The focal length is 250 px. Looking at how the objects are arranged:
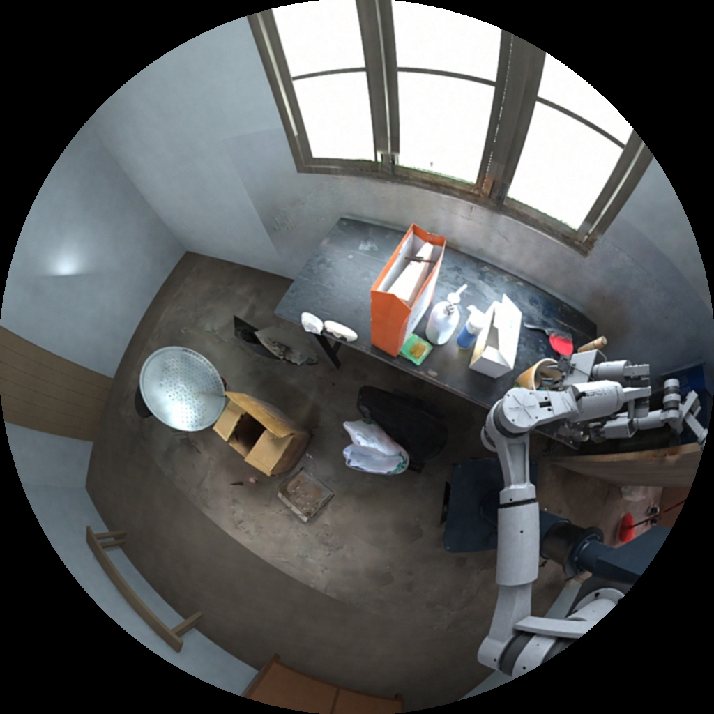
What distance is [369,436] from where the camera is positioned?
987 millimetres

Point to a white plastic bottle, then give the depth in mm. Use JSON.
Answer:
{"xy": [436, 326], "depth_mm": 662}

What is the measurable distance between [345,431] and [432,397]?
0.577 meters

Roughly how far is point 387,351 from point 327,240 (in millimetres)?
561

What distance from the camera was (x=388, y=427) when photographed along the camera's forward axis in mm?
1088

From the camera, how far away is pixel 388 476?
1.346m

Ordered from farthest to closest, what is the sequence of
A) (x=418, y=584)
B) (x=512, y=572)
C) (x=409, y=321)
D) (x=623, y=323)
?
(x=418, y=584)
(x=623, y=323)
(x=409, y=321)
(x=512, y=572)

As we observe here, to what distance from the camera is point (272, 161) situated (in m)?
0.846

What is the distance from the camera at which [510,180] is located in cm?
55.4

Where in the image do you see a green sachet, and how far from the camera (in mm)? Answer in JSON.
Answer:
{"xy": [413, 351], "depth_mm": 753}

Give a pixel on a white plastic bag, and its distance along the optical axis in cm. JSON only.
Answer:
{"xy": [388, 459], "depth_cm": 98.2}

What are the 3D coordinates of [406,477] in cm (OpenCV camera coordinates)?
(29.2, 71.9, 133.1)

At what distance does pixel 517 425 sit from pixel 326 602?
1.806 meters

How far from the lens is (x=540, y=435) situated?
128.3 cm

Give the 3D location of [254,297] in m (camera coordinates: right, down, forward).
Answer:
(-0.845, -0.493, 1.888)

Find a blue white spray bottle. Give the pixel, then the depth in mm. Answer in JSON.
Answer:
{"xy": [475, 330], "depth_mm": 616}

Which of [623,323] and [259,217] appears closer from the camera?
[623,323]

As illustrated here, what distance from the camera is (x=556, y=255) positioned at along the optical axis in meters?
0.663

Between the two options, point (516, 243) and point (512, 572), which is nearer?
point (512, 572)

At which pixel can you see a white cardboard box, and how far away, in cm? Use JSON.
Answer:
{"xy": [495, 363], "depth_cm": 62.1}

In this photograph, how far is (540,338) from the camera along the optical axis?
2.369 ft

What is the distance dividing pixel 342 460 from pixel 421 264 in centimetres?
123.6
